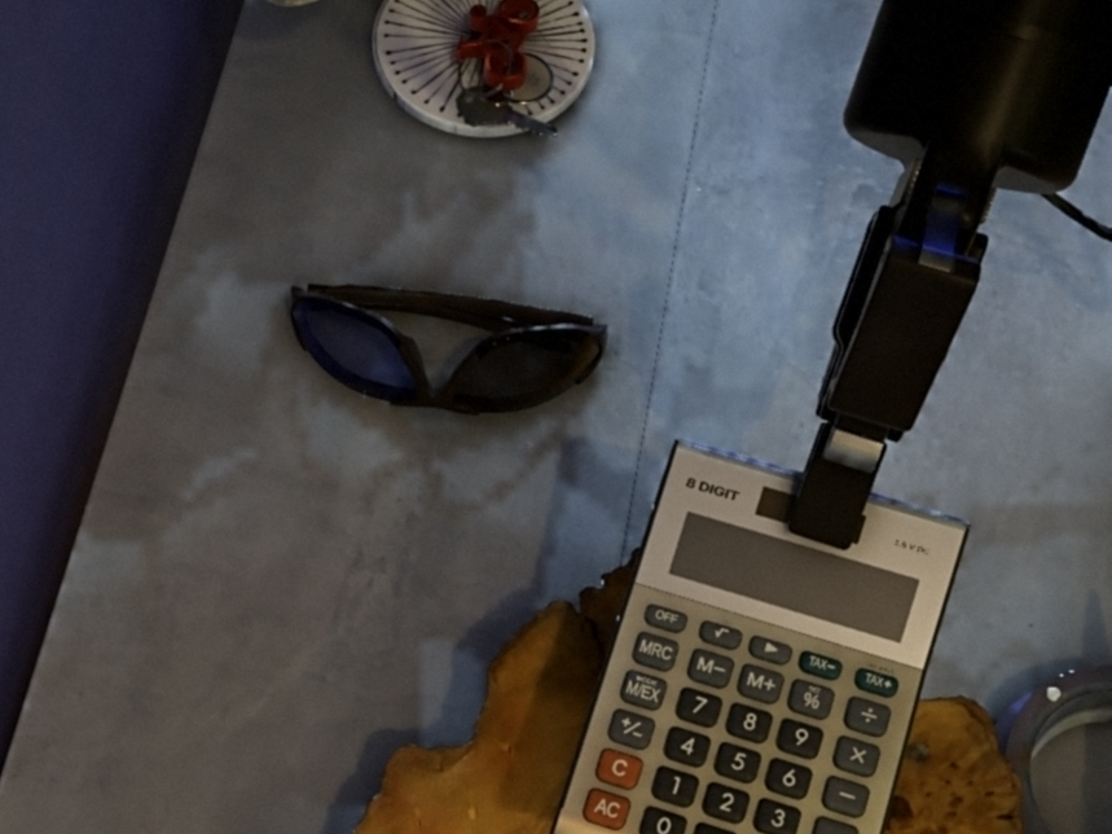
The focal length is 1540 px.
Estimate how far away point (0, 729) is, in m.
0.64
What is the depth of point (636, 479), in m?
0.65
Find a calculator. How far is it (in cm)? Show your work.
Position in the image: (722, 619)
Edges: (610, 641), (911, 731)
Size in the image = √((911 - 610)² + (731 - 641)²) = 314 px
Actual size ≈ 10.2 cm
Distance = focal length · actual size / size in the image = 1540 · 10.2 / 314 = 50.0 cm
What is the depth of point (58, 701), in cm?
60.9
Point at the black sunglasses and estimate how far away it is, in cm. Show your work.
Position in the image: (387, 355)
Edges: (294, 333), (594, 370)
Size in the image = √((594 - 294)² + (370 - 333)²) = 302 px
Actual size ≈ 13.0 cm
Distance = focal length · actual size / size in the image = 1540 · 13.0 / 302 = 66.3 cm
